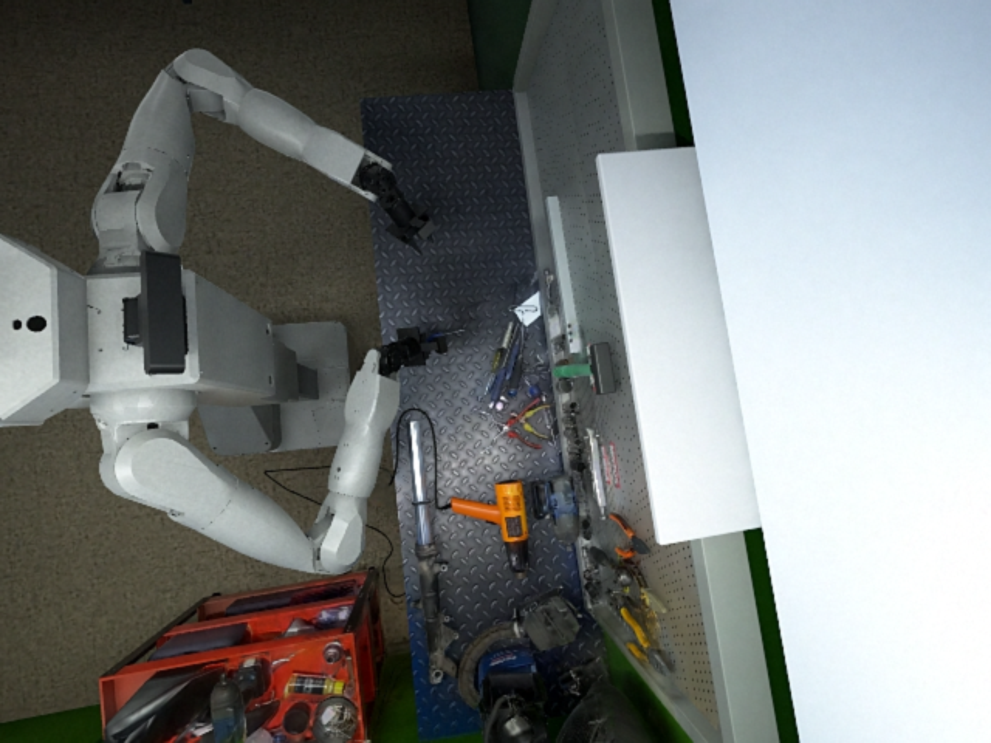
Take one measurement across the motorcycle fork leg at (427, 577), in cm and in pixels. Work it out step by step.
Physical size ≈ 44.0 cm
Edges: (418, 505), (441, 677)
Size in the image = √((441 − 418)² + (677 − 505)²) = 174 px
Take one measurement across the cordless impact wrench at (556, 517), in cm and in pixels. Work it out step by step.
Physical size ≈ 15.9 cm
Edges: (549, 476), (562, 544)
Size in the image = √((562 − 549)² + (544 − 476)²) = 69 px
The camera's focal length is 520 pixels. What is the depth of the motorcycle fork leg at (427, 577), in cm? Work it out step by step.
Distance from the camera = focal length × physical size / size in the image = 520 × 44.0 / 174 = 131.5 cm
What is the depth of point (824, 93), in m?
0.502
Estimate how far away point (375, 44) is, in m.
2.486
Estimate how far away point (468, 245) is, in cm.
151.6
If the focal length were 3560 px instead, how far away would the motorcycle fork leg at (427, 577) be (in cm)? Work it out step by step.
Distance from the camera = focal length × physical size / size in the image = 3560 × 44.0 / 174 = 900.2 cm
